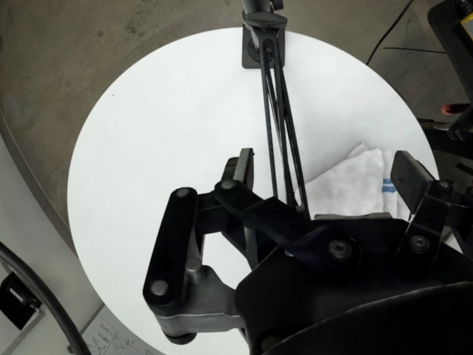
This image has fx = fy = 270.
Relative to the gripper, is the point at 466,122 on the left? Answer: no
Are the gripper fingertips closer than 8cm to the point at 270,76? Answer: no
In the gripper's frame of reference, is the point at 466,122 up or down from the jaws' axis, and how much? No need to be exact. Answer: 5cm down
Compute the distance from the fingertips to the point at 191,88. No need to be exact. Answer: 39cm
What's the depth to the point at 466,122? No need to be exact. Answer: 40cm
